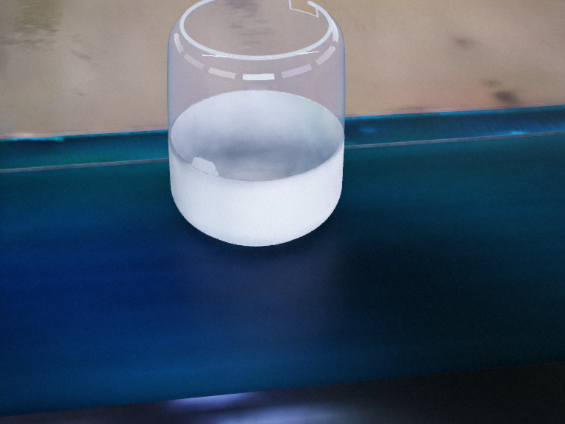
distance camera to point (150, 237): 995 mm
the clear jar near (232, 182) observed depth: 925 mm
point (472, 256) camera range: 978 mm
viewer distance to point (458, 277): 952 mm
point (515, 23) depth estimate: 1366 mm
